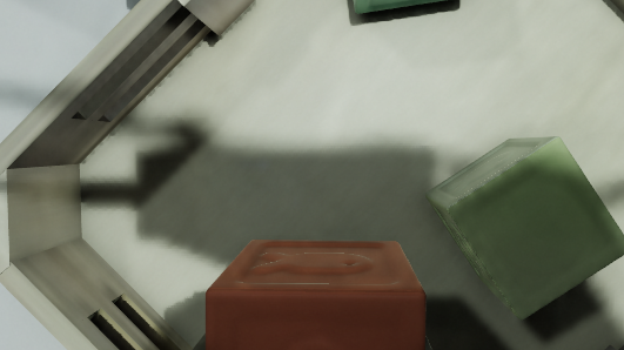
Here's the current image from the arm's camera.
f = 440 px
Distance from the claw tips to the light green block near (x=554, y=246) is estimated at 9.8 centimeters.
